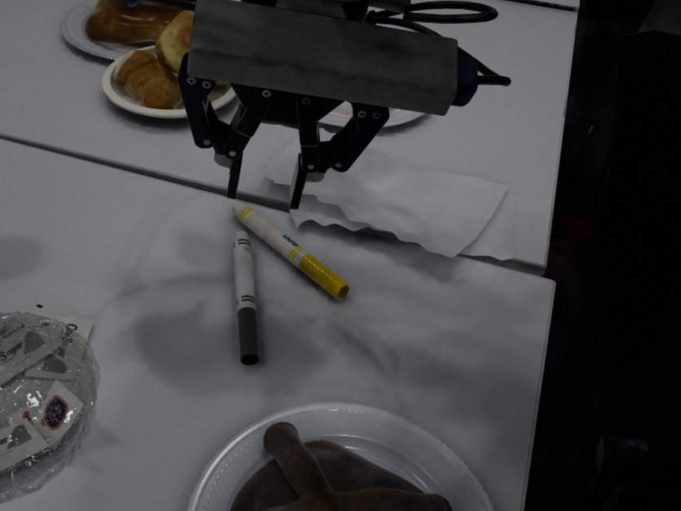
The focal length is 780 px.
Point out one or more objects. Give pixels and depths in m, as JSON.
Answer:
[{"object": "marker", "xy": [253, 223], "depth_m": 0.667}, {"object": "white torn sheet", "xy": [444, 220], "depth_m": 0.695}]

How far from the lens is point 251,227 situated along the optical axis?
2.196ft

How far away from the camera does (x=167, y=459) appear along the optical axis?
1.645 ft

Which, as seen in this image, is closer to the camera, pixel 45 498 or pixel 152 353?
pixel 45 498

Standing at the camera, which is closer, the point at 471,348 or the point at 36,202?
the point at 471,348

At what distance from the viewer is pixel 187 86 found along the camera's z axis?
0.488 metres

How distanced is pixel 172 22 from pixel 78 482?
1.661ft

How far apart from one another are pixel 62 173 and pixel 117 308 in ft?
0.623

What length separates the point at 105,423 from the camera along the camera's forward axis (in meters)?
0.518

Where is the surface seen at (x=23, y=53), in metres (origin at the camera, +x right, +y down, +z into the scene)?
(-0.363, -0.232, 0.880)

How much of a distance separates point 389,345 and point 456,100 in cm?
23.4

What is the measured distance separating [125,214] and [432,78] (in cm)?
37.6

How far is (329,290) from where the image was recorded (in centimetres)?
61.9

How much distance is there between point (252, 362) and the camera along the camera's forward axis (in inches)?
22.23

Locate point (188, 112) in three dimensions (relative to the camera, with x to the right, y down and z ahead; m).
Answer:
(-0.099, -0.092, 0.502)

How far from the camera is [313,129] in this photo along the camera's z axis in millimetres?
508

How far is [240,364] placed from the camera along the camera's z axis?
566 mm

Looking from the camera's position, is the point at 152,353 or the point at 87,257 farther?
the point at 87,257
